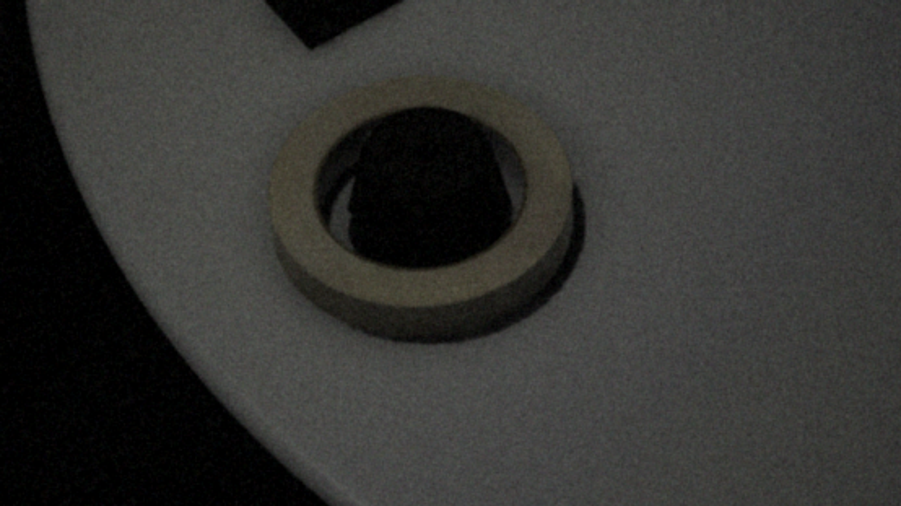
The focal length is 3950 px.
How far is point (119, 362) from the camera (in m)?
2.804
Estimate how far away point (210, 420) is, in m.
2.770
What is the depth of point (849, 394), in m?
1.425
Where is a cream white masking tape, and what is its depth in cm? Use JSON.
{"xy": [441, 300], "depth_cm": 143.2}
